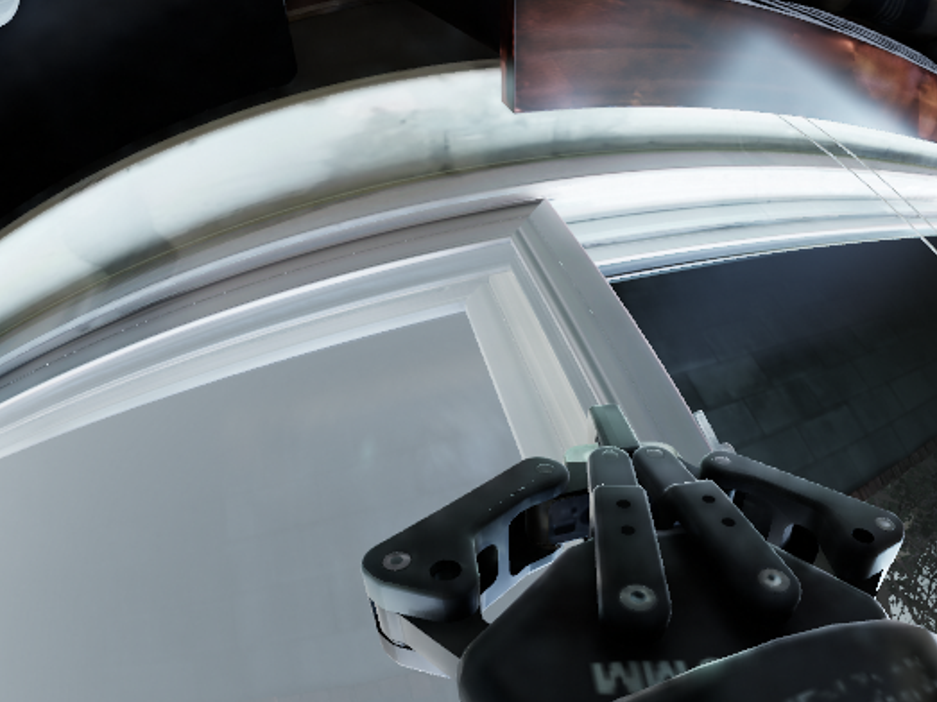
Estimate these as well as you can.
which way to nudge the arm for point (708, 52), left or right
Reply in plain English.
Point (708, 52)? right.
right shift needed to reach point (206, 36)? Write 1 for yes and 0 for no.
0
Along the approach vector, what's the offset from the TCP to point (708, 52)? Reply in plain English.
Around 68 millimetres to go.
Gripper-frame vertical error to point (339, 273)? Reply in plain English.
Shift 50 millimetres up.
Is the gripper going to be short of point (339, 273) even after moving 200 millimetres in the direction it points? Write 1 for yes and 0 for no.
0
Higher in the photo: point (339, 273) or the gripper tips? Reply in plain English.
Point (339, 273) is higher in the photo.
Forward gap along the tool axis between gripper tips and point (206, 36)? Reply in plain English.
Around 184 millimetres forward.
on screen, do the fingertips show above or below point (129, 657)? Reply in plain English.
The fingertips appear above point (129, 657) in the image.
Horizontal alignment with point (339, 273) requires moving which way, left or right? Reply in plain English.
It's left for point (339, 273).
